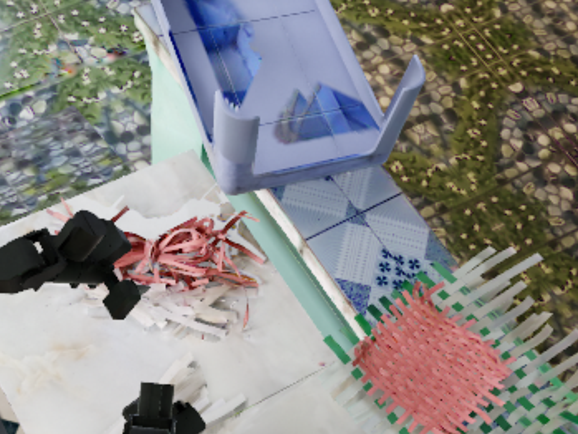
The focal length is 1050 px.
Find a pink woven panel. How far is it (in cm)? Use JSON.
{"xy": [413, 315], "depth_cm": 200.7}
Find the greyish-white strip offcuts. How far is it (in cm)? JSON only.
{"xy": [176, 332], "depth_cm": 209.4}
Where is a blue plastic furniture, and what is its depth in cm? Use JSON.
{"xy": [275, 70], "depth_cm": 231.3}
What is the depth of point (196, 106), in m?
2.161
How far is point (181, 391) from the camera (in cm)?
201.4
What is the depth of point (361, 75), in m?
2.263
